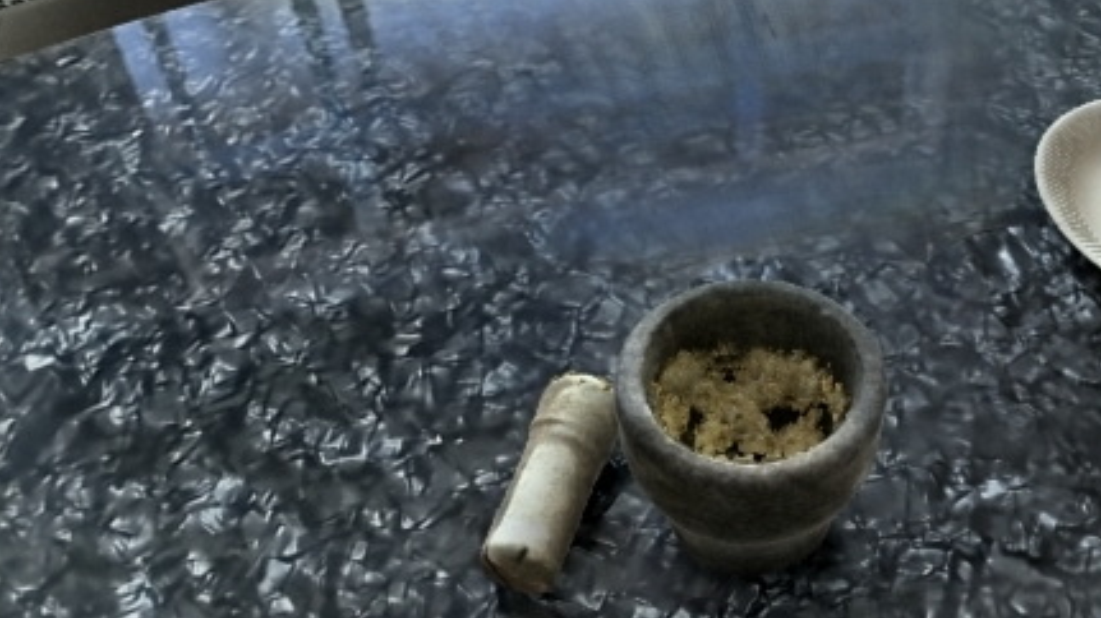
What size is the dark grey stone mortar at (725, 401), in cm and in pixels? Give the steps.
True size: about 11.0 cm
Opposite edges: (631, 332), (853, 495)
Size in pixels = sqrt((853 - 631)^2 + (495 - 332)^2) = 275 px
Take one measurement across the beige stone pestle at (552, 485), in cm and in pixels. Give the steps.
True size: about 10.2 cm
Opposite edges: (513, 589), (594, 378)
Size in pixels = sqrt((594 - 513)^2 + (589 - 378)^2) = 226 px
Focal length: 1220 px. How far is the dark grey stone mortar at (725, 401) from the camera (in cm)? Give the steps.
Depth = focal length * true size / size in pixels = 1220 * 11.0 / 275 = 48.8 cm
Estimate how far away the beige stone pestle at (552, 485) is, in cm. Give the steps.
Depth = focal length * true size / size in pixels = 1220 * 10.2 / 226 = 55.1 cm
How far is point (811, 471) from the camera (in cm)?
43.1
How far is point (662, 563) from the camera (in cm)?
52.6
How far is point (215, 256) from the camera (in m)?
0.718
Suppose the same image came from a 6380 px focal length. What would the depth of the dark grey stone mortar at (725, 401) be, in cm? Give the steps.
Depth = focal length * true size / size in pixels = 6380 * 11.0 / 275 = 255.2 cm
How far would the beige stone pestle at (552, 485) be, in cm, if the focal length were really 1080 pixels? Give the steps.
Depth = focal length * true size / size in pixels = 1080 * 10.2 / 226 = 48.7 cm
